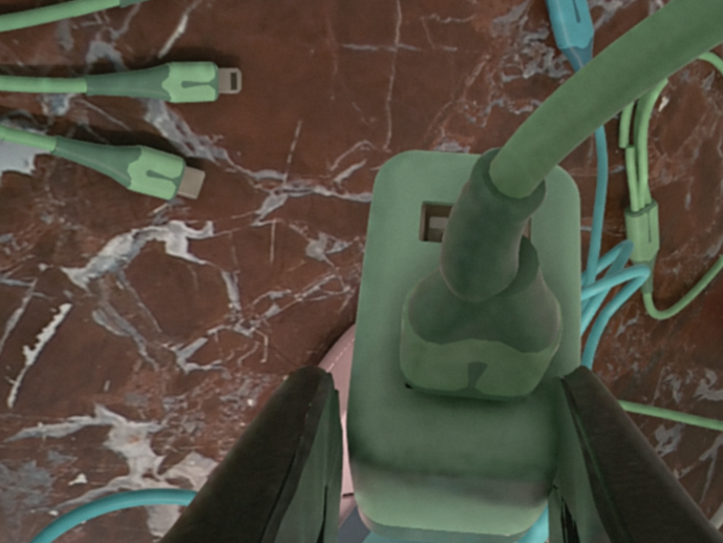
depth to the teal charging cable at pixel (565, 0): 295 mm
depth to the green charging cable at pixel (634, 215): 345 mm
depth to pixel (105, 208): 242 mm
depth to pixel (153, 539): 282 mm
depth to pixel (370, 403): 92 mm
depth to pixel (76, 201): 237 mm
